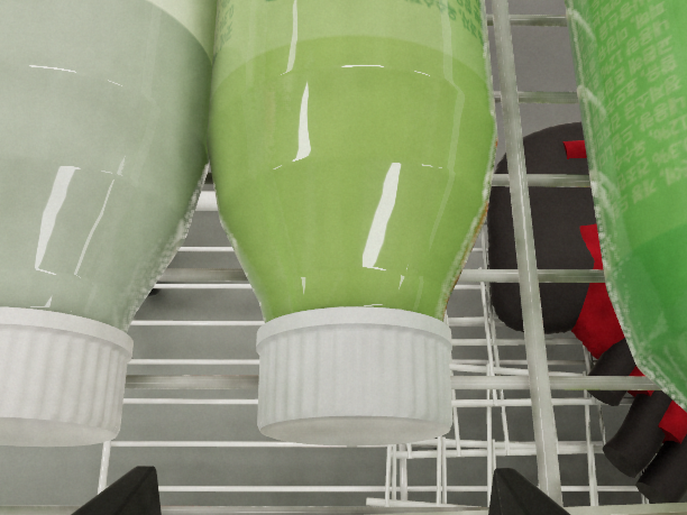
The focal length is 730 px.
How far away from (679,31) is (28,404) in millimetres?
114

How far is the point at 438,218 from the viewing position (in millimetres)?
113

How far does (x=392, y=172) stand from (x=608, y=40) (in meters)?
0.051

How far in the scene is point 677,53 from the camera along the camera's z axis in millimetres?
115

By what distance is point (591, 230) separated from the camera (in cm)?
40.8

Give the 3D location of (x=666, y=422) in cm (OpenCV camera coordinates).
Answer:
(16.2, 8.3, 36.7)

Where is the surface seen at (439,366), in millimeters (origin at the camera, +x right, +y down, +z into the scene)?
(15, 17, 112)

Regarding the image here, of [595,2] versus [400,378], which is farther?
[595,2]

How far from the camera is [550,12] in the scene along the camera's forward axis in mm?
648

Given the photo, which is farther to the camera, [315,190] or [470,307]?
[470,307]

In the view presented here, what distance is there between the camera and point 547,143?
431mm

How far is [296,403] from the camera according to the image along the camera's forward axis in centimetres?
10.5

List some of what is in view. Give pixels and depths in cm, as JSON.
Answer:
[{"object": "snack rack", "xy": [507, 95], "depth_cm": 17.1}]

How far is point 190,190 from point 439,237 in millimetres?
46

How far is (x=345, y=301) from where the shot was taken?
109 millimetres

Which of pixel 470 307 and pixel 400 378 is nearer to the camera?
pixel 400 378

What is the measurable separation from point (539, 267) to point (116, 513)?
0.339 metres

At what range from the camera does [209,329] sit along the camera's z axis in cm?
53.8
